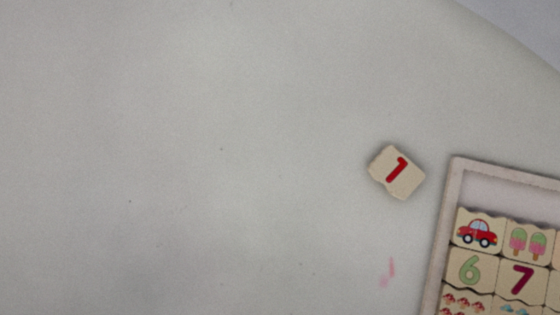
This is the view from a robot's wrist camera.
Can I get the width of the picture tile near x=539, y=247, in cm? Answer in JSON.

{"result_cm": 3.6}

I'd like to know the width of the number tile near x=514, y=273. (Unit: cm) Answer in JSON.

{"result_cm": 3.6}

How far is the picture tile near x=539, y=247 to the number tile near x=514, y=273, in cm? Answer in JSON.

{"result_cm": 2.7}

